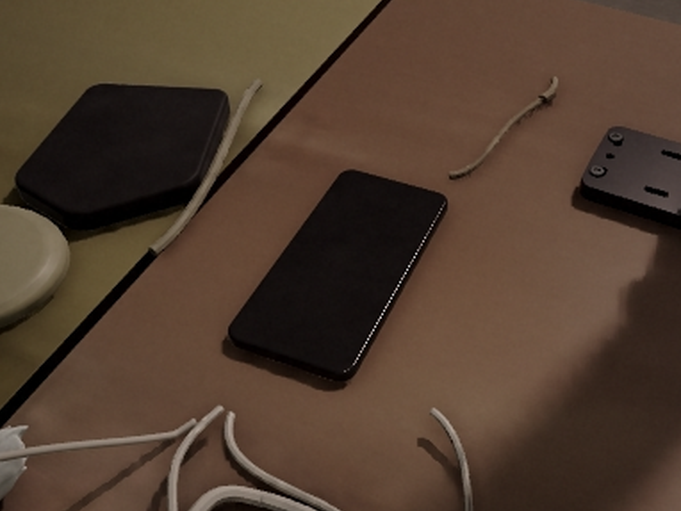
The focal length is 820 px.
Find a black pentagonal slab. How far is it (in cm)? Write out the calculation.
Location: (98, 137)
Endpoints: (28, 157), (213, 157)
Size in pixels = 213 - 28 = 185 px
Physical size ≈ 11.3 cm
Distance = focal length · physical size / size in pixels = 820 · 11.3 / 185 = 50.1 cm
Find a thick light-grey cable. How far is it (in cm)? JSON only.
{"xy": [198, 506], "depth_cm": 34.4}
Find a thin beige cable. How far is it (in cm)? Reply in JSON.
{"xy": [551, 91], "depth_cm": 57.2}
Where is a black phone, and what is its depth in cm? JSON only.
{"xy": [343, 275], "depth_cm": 44.7}
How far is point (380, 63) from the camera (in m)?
0.61
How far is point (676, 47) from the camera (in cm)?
62.9
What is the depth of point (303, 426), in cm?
39.0
